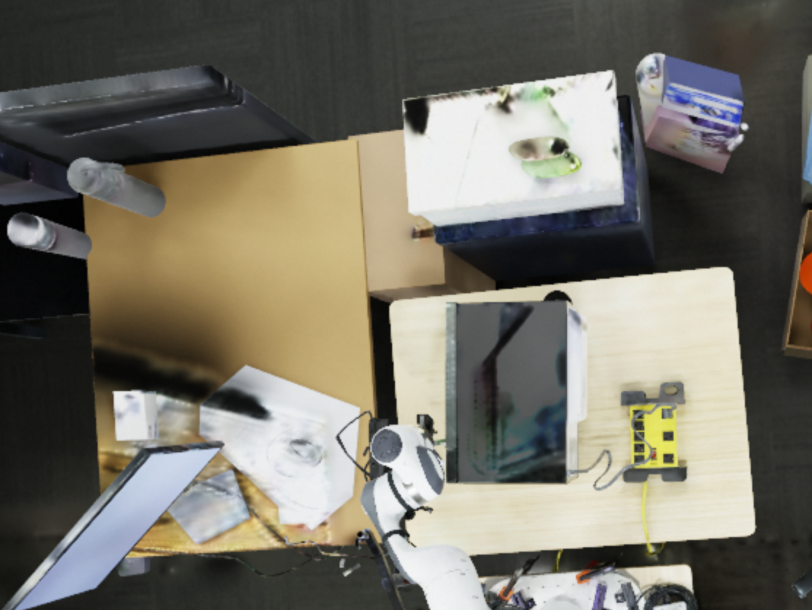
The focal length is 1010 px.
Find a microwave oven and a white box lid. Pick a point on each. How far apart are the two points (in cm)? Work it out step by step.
Microwave oven: at (519, 422), depth ~ 238.7 cm
White box lid: at (452, 129), depth ~ 250.7 cm
Offset across the image ~ 74.8 cm
Depth offset = 250.7 - 238.7 = 12.0 cm
Distance = sqrt(offset across the image**2 + depth offset**2) = sqrt(74.8**2 + 12.0**2) = 75.8 cm
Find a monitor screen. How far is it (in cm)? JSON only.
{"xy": [126, 505], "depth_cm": 251.9}
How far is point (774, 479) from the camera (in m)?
3.385
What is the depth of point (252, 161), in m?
2.877
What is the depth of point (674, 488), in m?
2.589
